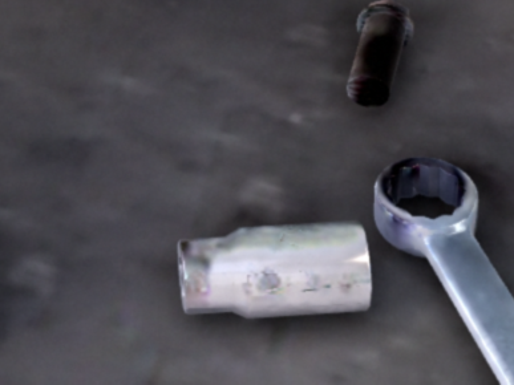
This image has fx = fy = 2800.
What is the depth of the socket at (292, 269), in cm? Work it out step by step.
Physical span ~ 4.3 cm
Edge pixels: (179, 277), (370, 264)
Span in the image = sqrt((370 - 179)**2 + (277 - 264)**2) = 191 px
Depth = focal length * physical span / span in the image = 2800 * 4.3 / 191 = 63.0 cm
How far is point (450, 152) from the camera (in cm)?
69.3
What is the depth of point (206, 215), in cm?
67.9
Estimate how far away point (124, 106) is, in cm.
71.4
